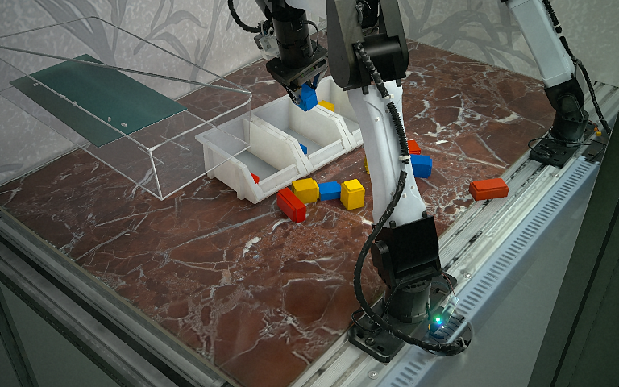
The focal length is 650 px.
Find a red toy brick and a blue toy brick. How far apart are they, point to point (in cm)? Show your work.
Red toy brick: at (299, 207), depth ≈ 111.6 cm
Blue toy brick: at (326, 192), depth ≈ 117.8 cm
Offset in the image plane ≈ 5.4 cm
Depth offset = 117.8 - 111.6 = 6.2 cm
Distance = √(offset in the image plane² + depth offset²) = √(5.4² + 6.2²) = 8.2 cm
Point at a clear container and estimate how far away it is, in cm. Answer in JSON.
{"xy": [141, 160], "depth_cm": 61.3}
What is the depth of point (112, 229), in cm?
111.3
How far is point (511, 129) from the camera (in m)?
1.391
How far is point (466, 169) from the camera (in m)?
1.268
